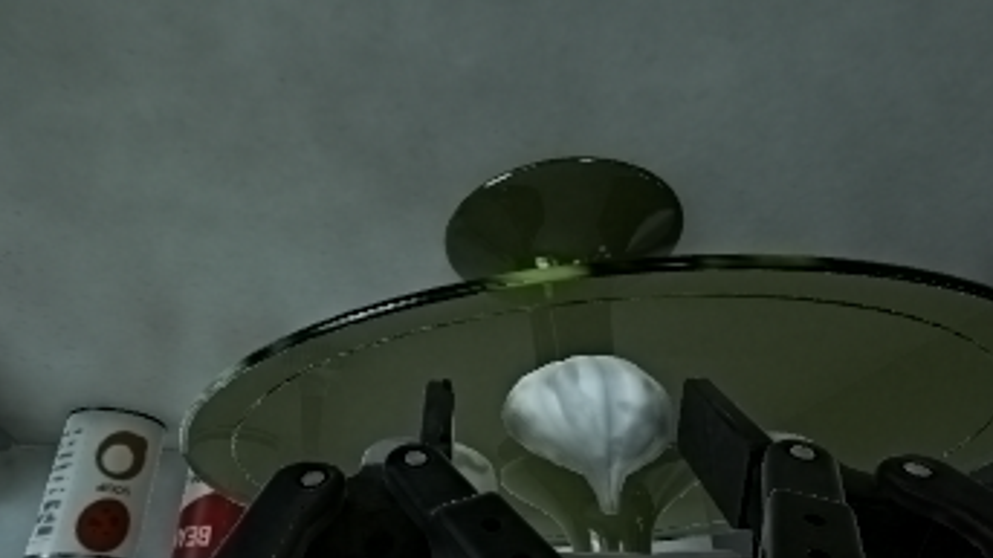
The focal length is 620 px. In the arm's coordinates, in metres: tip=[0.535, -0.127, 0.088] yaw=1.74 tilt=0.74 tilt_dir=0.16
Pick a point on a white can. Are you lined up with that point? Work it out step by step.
White can: pixel (85, 530)
Going straight down, the gripper lands at: (559, 368)
Offset right in the picture ≈ -0.294 m
Offset up in the picture ≈ -0.302 m
Picture right, in the arm's axes = (cos(yaw), sin(yaw)) = (cos(1.74), sin(1.74)) = (-0.168, 0.986)
Picture up, in the arm's axes = (-sin(yaw), cos(yaw)) = (-0.986, -0.168)
Move = offset right × picture right + offset up × picture up = -0.294 × (-0.168, 0.986) + (-0.302) × (-0.986, -0.168) = (0.347, -0.239) m
New position = tip + move = (0.535, -0.127) + (0.347, -0.239) = (0.882, -0.366) m
Distance to move = √(0.347² + (-0.239)²) = 0.421 m
Lined up (within 0.02 m)? 0.421 ≥ 0.02, so no
